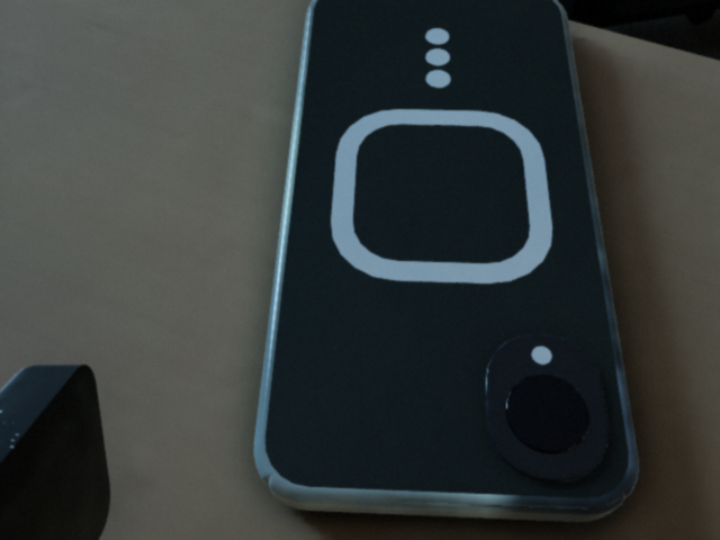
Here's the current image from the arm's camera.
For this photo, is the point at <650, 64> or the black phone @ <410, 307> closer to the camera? The black phone @ <410, 307>
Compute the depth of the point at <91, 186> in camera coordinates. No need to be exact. 18 centimetres
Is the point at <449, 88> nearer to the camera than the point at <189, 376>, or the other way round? The point at <189, 376>
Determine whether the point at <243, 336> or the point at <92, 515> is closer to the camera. The point at <92, 515>
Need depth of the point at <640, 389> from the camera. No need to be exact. 15 centimetres
